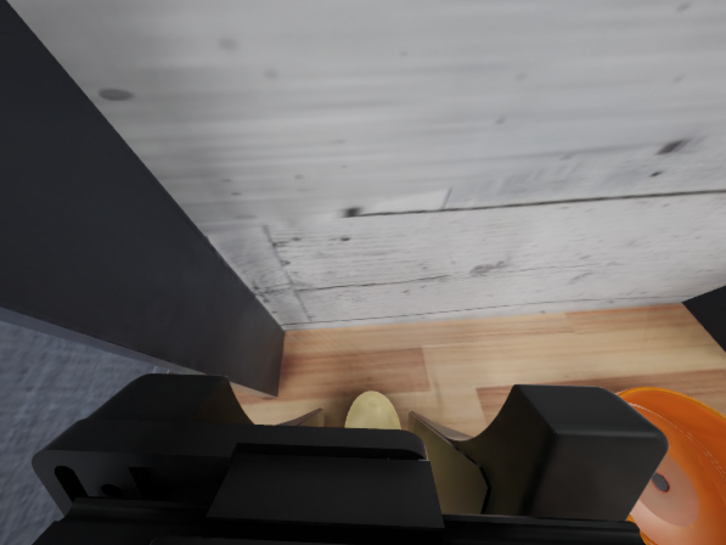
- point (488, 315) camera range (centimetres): 19
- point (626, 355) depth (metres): 0.17
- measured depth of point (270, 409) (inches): 6
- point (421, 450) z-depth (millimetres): 36
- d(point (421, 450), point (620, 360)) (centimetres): 23
